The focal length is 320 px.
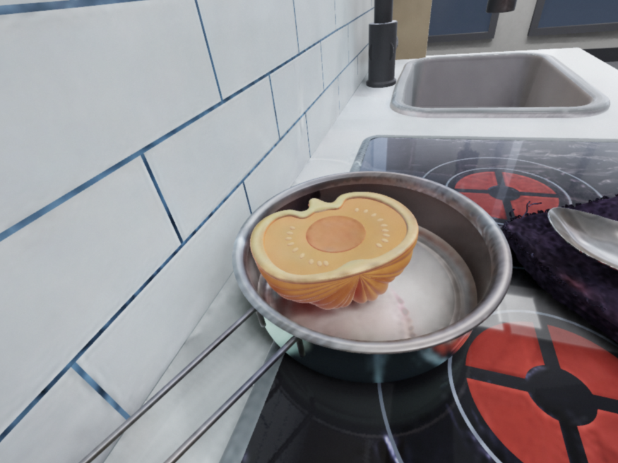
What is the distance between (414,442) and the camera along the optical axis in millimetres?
89

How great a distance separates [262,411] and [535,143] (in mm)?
242

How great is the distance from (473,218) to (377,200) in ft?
0.121

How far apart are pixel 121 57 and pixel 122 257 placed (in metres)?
0.057

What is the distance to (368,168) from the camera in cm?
21.7

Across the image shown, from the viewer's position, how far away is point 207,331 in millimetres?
131

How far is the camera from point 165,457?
96 millimetres

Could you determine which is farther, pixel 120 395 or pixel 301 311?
pixel 301 311

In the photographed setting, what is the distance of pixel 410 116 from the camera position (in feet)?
0.976

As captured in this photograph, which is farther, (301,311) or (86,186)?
(301,311)

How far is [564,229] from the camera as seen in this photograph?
11.4 centimetres

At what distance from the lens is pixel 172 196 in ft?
0.365

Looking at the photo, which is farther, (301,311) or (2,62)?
(301,311)

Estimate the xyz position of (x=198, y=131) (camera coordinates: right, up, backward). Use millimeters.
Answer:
(-43, 39, -120)

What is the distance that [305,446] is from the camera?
0.299 feet

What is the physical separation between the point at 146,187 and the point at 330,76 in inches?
8.94

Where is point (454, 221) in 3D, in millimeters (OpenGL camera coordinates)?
(61, 4, -133)

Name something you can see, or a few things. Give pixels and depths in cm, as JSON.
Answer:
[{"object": "spoon", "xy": [600, 233], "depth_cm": 11.8}, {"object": "orange pumpkin", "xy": [344, 253], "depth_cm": 10.7}]
